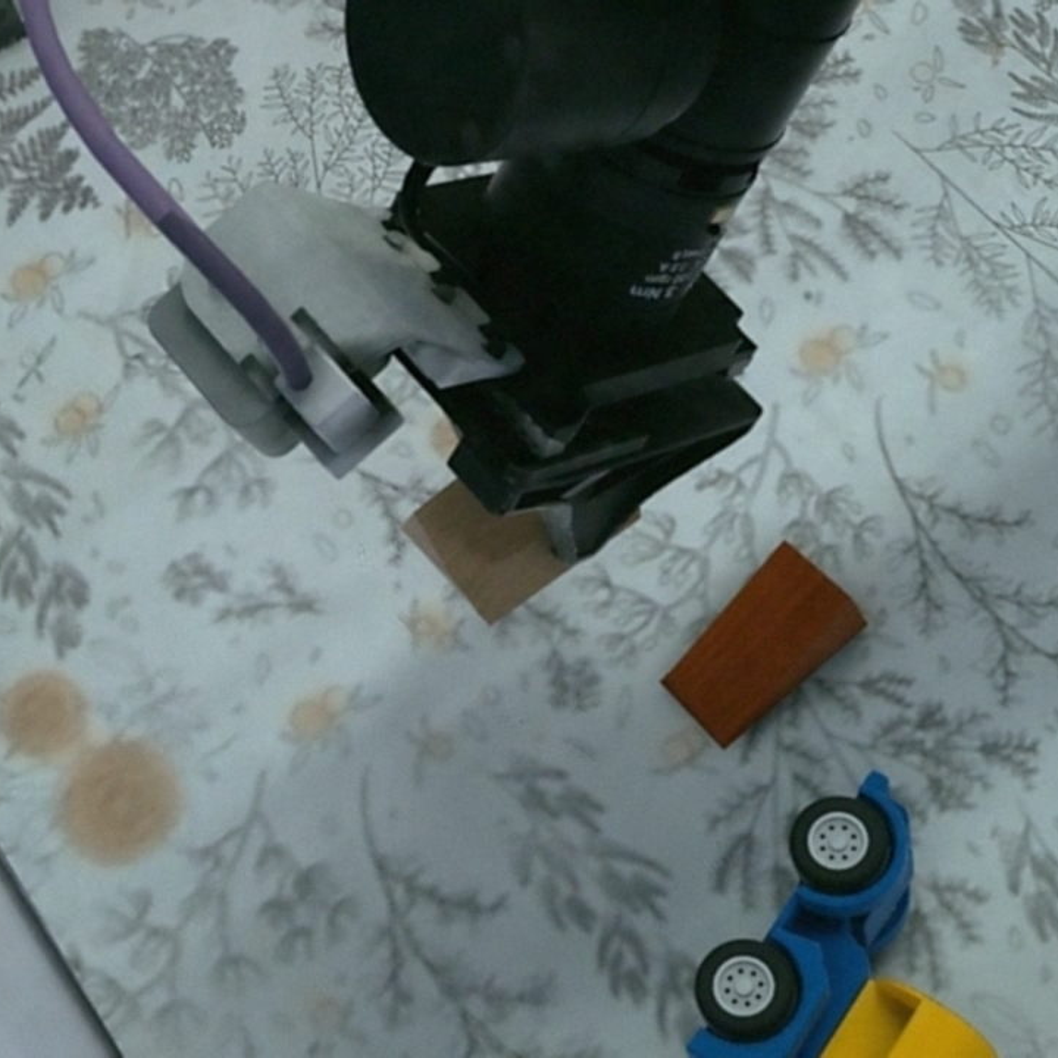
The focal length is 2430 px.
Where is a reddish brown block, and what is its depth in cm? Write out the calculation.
Position in the image: (785, 628)
Opposite edges: (687, 712), (830, 578)
Span in the image = sqrt((830 - 687)**2 + (712 - 578)**2) = 196 px
Actual span ~ 6.0 cm
Distance from the camera = focal length * actual span / span in the image = 2430 * 6.0 / 196 = 74.4 cm
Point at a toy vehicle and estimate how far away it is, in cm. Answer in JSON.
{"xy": [832, 855], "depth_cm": 67.0}
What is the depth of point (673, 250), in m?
0.587
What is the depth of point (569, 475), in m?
0.601
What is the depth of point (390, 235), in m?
0.595
